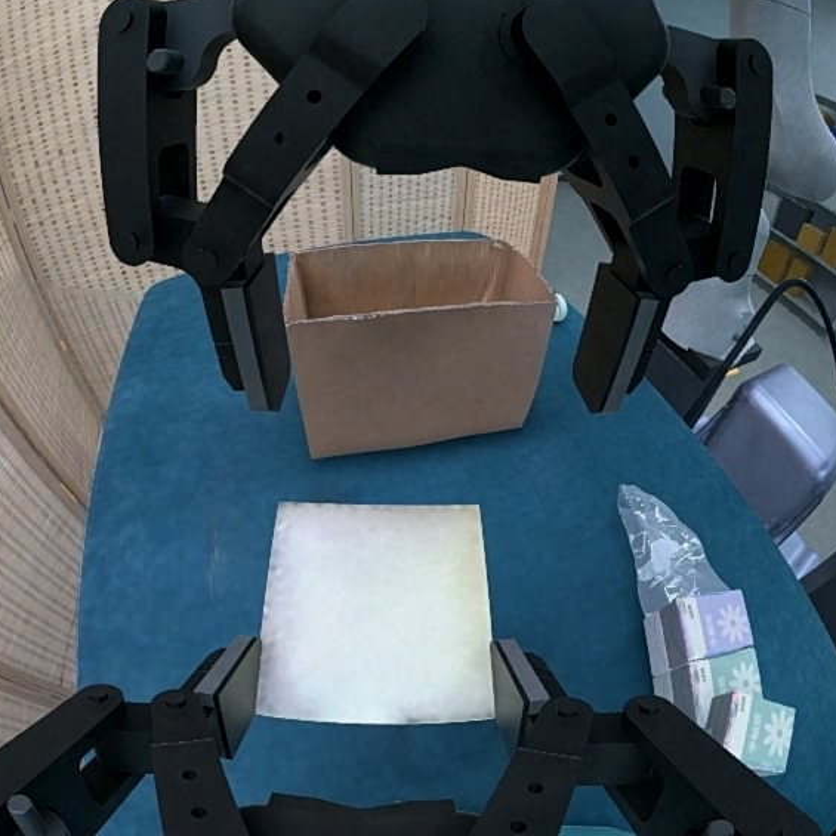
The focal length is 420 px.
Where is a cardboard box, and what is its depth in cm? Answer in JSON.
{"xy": [420, 382], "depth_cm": 36.2}
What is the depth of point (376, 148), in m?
0.07
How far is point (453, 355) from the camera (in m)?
0.35
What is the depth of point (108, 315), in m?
1.11
